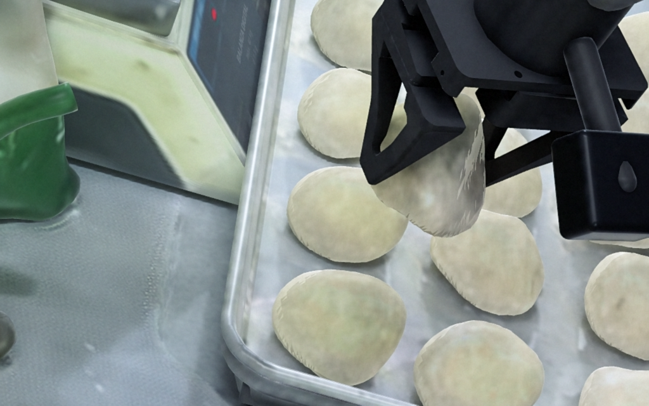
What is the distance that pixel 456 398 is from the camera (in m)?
1.15

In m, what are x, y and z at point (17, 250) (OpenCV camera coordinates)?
(-0.164, 0.026, 1.200)

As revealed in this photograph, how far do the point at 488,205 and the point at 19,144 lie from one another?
11.31 inches

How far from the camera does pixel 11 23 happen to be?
1.18m

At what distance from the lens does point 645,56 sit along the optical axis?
145.3cm

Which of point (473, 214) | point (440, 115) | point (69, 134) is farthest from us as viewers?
point (69, 134)

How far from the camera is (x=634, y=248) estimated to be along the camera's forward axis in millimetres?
1338

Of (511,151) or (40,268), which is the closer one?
(511,151)

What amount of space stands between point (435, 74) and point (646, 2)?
2.111ft

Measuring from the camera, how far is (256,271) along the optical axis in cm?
121.5

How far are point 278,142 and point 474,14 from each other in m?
0.38

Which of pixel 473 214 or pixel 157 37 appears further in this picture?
pixel 157 37

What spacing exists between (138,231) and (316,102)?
0.13 meters

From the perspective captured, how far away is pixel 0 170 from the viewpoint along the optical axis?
1.18 metres

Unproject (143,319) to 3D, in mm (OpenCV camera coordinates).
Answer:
(-96, 62, 1192)

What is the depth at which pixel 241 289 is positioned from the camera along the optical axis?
3.821 ft

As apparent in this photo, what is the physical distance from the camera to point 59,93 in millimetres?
1021
